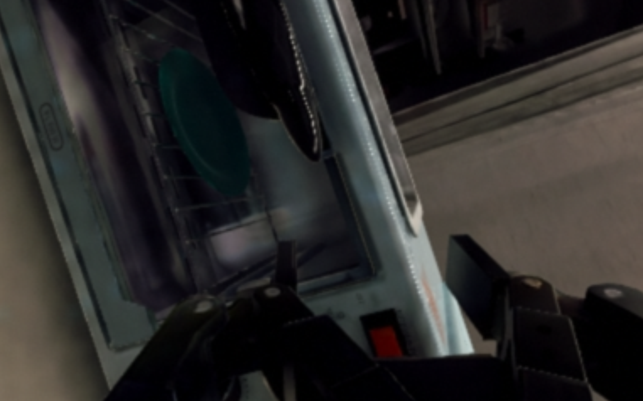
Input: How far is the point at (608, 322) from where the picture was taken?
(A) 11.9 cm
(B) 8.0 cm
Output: (A)
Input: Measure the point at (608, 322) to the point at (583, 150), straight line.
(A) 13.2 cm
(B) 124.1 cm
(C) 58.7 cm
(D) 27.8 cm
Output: (B)
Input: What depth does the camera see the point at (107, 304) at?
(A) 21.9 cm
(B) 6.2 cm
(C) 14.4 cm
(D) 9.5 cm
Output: (A)
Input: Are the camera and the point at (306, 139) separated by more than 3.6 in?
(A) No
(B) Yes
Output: (B)
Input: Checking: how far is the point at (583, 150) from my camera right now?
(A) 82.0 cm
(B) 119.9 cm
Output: (B)
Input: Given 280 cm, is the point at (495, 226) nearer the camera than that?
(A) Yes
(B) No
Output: (A)
